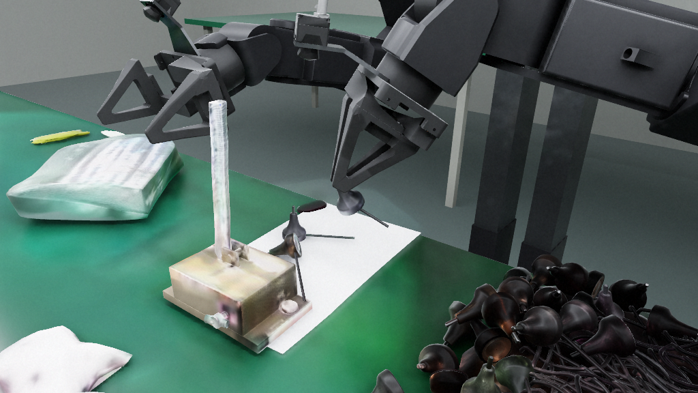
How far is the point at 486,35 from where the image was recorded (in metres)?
0.37

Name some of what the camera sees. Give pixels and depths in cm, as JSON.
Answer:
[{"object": "dark bell-shaped cone", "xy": [346, 206], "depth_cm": 44.0}, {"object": "flat yellow scrap", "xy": [47, 139], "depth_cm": 80.5}]

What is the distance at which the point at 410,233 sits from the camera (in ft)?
1.81

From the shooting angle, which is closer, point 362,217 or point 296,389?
point 296,389

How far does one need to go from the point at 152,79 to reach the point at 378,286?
35.5cm

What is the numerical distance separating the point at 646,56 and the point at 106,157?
60.2 cm

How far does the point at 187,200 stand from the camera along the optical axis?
0.62 m

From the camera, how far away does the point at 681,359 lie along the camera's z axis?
1.102ft

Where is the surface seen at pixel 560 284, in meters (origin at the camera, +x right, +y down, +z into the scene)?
(0.176, 0.073, 0.404)

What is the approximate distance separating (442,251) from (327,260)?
125 millimetres

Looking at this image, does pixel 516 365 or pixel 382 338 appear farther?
pixel 382 338

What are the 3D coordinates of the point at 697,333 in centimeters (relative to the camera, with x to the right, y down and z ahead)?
(25.0, 9.8, 34.7)

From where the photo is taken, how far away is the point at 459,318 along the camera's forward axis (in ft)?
1.17

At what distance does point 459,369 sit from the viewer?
1.189 ft

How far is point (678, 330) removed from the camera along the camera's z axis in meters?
0.35

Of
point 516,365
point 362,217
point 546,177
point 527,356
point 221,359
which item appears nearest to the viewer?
point 516,365

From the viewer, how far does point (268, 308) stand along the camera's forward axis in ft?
1.29

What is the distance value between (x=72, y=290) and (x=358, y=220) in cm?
30.2
